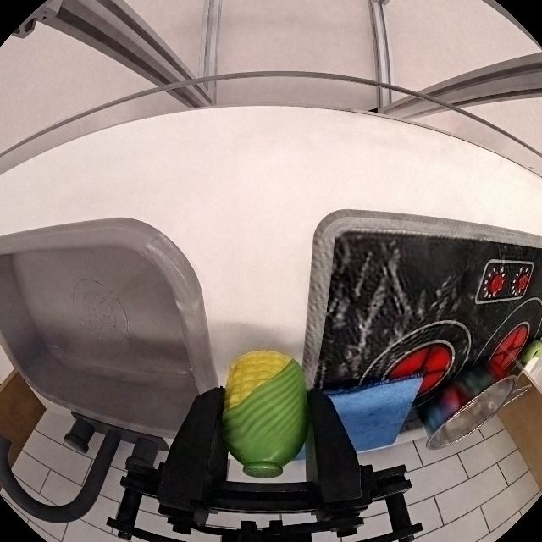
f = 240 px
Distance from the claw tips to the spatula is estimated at 25.3 cm.
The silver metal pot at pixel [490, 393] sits 23.0 cm from the gripper's fingertips.
